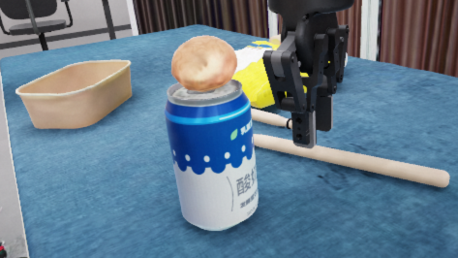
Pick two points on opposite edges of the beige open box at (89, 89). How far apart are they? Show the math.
Actual size: about 15.7 cm
Edge pixels: (30, 116), (130, 72)
Apparent size = sqrt((130 - 30)^2 + (116 - 72)^2) = 109 px
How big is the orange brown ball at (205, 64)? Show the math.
Actual size: about 4.6 cm
Edge pixels: (171, 64), (236, 64)
Apparent size = 236 - 171 = 65 px
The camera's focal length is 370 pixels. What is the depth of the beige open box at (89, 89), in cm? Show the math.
Distance = focal length * actual size / apparent size = 370 * 15.7 / 109 = 53.3 cm
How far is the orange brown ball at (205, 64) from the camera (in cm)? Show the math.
Distance = focal length * actual size / apparent size = 370 * 4.6 / 65 = 26.2 cm
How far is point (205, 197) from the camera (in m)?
0.28
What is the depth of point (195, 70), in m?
0.25
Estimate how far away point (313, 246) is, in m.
0.28
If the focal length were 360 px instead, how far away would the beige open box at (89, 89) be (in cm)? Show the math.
Distance = focal length * actual size / apparent size = 360 * 15.7 / 109 = 51.9 cm
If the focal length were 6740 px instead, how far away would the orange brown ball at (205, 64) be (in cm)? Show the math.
Distance = focal length * actual size / apparent size = 6740 * 4.6 / 65 = 477.0 cm
